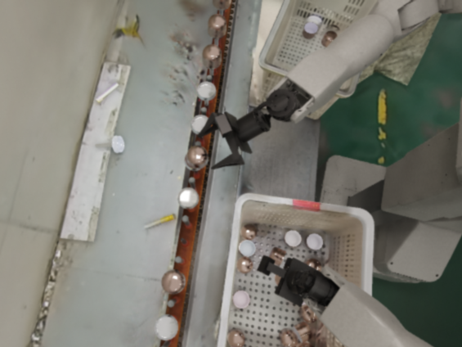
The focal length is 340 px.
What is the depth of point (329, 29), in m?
1.351
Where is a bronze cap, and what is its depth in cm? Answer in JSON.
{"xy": [193, 159], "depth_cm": 83.6}
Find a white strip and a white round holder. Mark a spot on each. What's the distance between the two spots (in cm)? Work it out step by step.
White strip: pixel (74, 223), depth ≈ 101.2 cm
White round holder: pixel (116, 146), depth ≈ 103.3 cm
Difference across the image ≈ 26.2 cm
Depth difference = 103.3 − 101.2 = 2.1 cm
Distance = √(difference across the image² + depth difference²) = √(26.2² + 2.1²) = 26.3 cm
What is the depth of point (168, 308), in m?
0.916
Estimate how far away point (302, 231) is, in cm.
115.7
